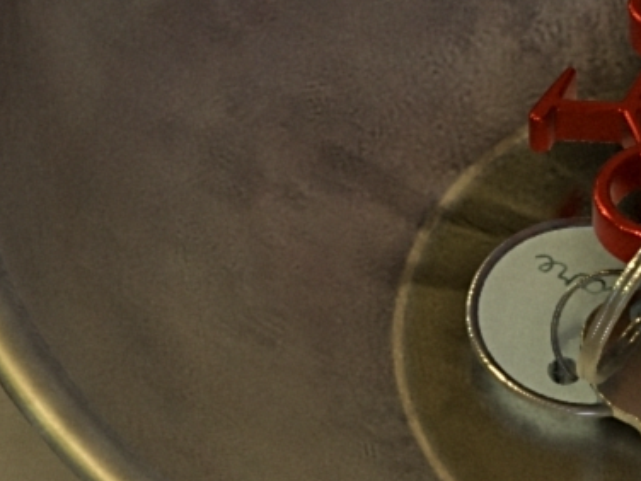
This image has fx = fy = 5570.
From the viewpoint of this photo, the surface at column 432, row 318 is 749 mm away.
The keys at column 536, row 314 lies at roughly 743 mm from the camera.
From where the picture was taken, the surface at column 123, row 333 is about 718 mm away.
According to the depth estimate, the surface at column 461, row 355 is 745 mm from the camera.
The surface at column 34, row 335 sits 662 mm from the camera.
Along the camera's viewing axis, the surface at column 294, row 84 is 755 mm out.
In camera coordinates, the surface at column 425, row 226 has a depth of 757 mm.
